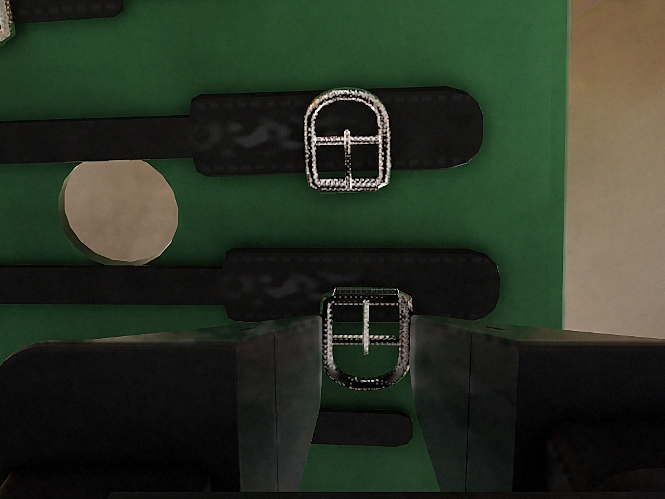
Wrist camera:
Question: Is the gripper pointing at the strap located at (x=242, y=142) tightly enough, meaning within 0.03 m? Answer yes or no.
Answer: No

Question: Along the approach axis, how far is the small silver metal buckle located at (x=308, y=122) ahead of the jaws in meters?
Answer: About 0.017 m, forward only.

Question: In the wrist camera's image, what's the vertical gap between the small silver metal buckle located at (x=308, y=122) and the gripper's pointing direction in meters?
Answer: You need 0.041 m up.

Question: Based on this wrist cam shot, is the small silver metal buckle located at (x=308, y=122) left of where the TCP is now? Answer yes or no.
Answer: Yes

Question: Along the gripper's pointing direction, would the strap located at (x=242, y=142) lie beyond a 0.04 m advance? Answer yes or no.
Answer: No

